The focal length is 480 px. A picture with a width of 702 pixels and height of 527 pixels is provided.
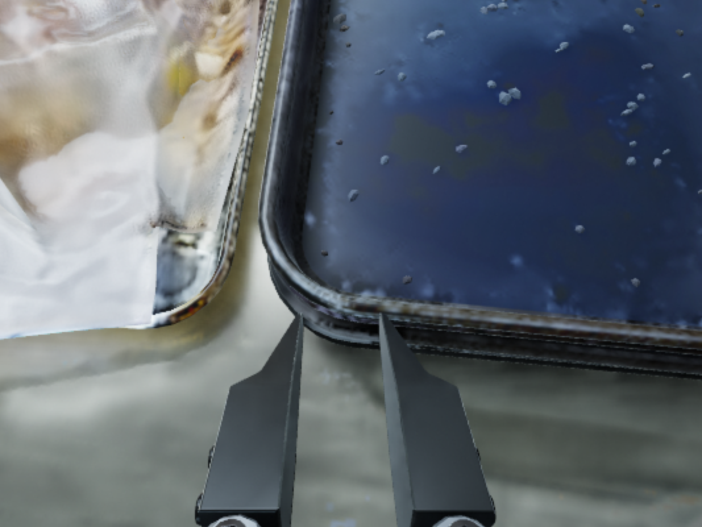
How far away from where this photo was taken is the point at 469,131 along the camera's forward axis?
23.0cm

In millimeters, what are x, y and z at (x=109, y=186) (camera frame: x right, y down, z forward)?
(-136, -43, 266)

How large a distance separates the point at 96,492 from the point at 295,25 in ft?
0.763

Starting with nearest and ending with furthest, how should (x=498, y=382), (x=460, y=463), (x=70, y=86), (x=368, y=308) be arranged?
(x=460, y=463), (x=368, y=308), (x=498, y=382), (x=70, y=86)

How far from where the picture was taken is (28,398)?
0.230 m

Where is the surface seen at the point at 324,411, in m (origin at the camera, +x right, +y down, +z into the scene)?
(-0.013, 0.074, 0.234)

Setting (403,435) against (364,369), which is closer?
(403,435)

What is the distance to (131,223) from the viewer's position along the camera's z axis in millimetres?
253

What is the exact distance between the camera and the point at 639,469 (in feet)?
0.752

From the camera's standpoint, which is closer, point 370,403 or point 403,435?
point 403,435

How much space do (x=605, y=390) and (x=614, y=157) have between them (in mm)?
114

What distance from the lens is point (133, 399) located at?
23.2 cm

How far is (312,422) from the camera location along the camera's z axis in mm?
231

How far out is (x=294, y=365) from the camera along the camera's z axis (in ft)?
0.326

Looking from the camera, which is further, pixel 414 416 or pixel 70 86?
pixel 70 86

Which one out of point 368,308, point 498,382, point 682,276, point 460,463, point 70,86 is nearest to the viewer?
point 460,463

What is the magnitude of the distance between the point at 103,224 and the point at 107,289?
0.042m

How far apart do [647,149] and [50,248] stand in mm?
299

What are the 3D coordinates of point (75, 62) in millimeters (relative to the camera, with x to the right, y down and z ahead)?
(-156, -114, 269)

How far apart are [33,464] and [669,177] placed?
326mm

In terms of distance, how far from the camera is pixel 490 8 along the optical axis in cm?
25.9

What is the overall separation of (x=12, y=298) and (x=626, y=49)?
33.3 centimetres

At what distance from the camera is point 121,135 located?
0.284 metres
